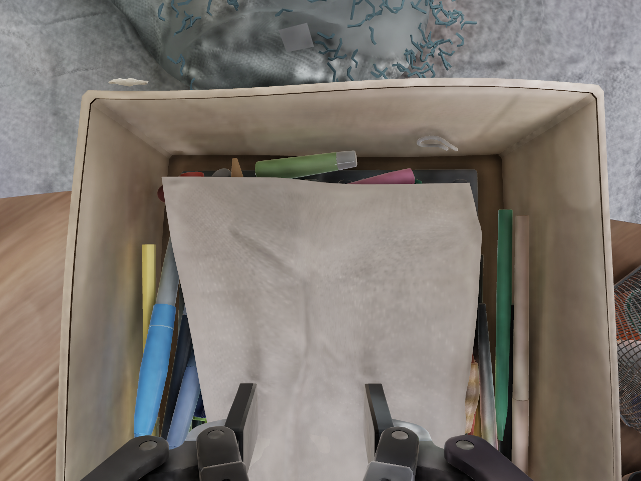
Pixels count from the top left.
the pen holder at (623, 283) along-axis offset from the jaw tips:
8.2 centimetres
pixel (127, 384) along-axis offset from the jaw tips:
3.5 centimetres
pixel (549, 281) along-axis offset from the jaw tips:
3.3 centimetres
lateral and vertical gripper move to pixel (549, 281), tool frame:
10.8 centimetres to the right, then 4.3 centimetres up
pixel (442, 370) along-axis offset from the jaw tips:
1.6 centimetres
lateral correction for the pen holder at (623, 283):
17.2 centimetres to the right
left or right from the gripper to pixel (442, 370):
Right
